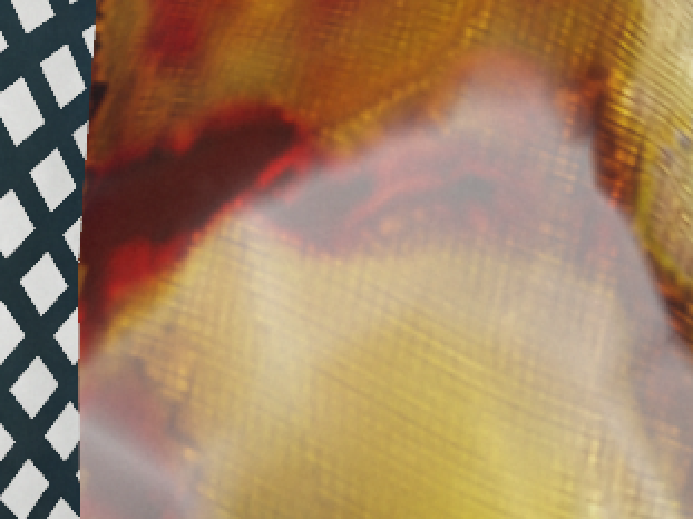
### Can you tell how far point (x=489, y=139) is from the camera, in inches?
4.8in

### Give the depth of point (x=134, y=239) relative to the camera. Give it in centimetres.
12.7cm

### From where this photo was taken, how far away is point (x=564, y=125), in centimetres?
12.1cm

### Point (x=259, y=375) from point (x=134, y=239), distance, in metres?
0.024m

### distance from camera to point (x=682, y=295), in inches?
4.8in

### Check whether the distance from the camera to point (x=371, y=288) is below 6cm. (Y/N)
N

